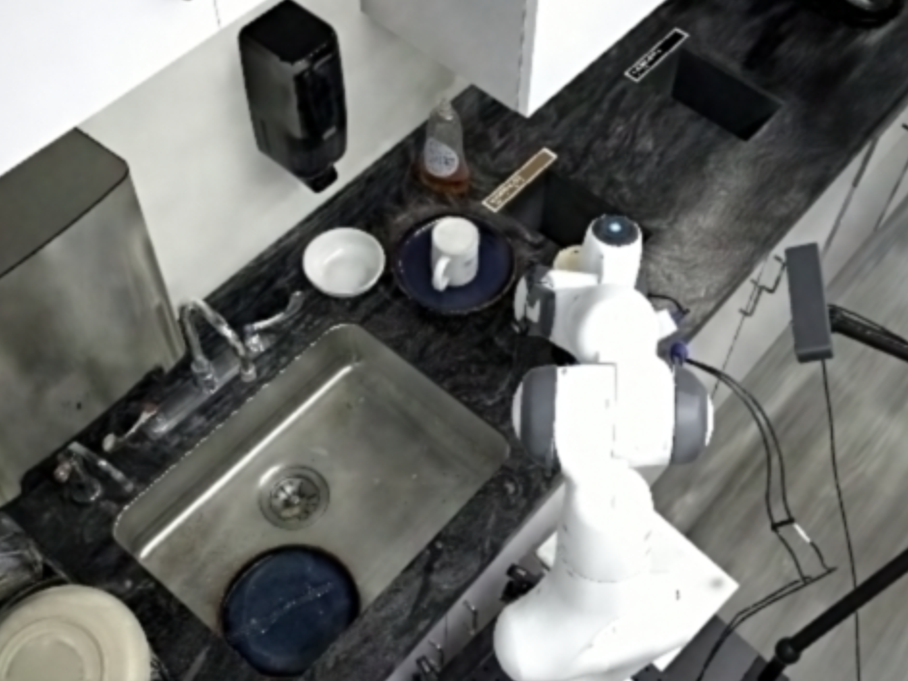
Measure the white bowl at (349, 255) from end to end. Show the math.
Physical size: about 13.9 cm
Edges: (303, 262), (383, 262)
Apparent size = 383 - 303 = 80 px
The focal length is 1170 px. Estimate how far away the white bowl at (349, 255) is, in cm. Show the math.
Depth = focal length * physical size / apparent size = 1170 * 13.9 / 80 = 203.3 cm
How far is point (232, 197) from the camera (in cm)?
180.1
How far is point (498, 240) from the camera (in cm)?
211.7
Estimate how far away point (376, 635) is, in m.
1.707
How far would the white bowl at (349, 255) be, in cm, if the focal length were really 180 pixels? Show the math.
Depth = focal length * physical size / apparent size = 180 * 13.9 / 80 = 31.3 cm
